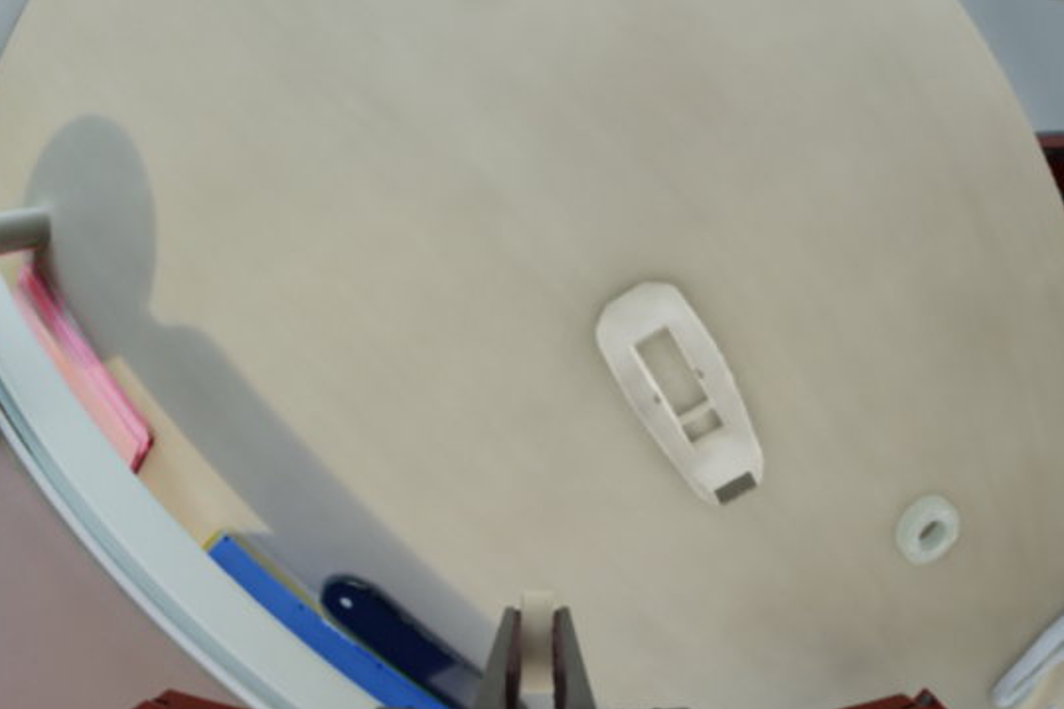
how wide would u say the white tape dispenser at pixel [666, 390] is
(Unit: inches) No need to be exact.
Around 2 inches across.
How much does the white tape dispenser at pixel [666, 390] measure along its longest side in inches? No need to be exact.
My estimate is 5 inches.
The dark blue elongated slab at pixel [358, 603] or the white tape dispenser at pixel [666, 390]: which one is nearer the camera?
That would be the white tape dispenser.
